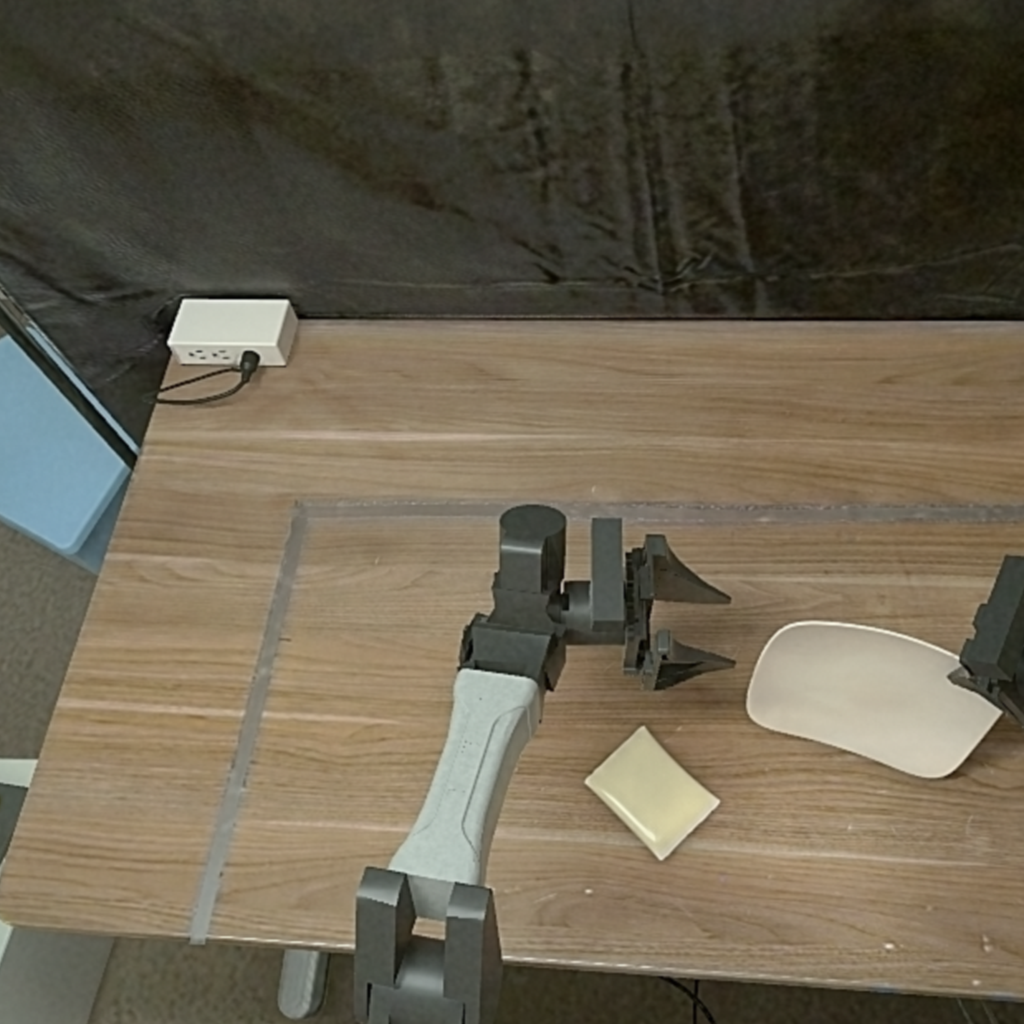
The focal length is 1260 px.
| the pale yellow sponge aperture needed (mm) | 105 |
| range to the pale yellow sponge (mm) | 1196 |
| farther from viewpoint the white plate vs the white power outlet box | white power outlet box |
